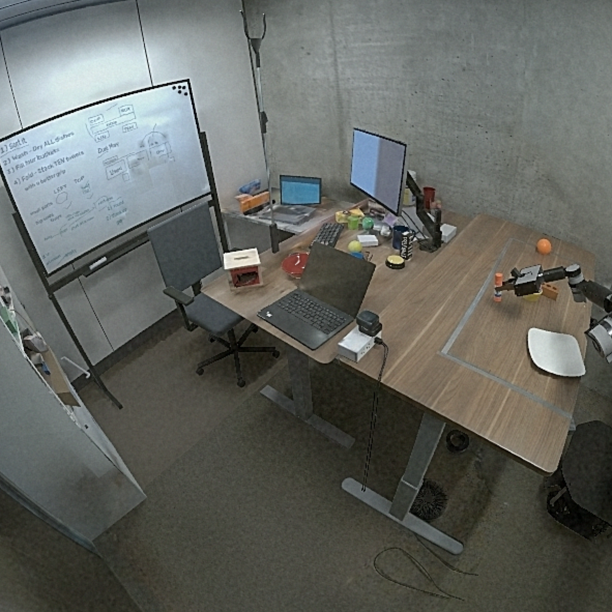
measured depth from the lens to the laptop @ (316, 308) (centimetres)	139
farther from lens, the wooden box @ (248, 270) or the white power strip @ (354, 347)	wooden box
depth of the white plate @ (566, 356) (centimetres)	102
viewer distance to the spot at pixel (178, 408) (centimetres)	207
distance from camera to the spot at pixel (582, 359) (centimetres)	100
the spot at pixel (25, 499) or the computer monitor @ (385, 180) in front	spot at pixel (25, 499)
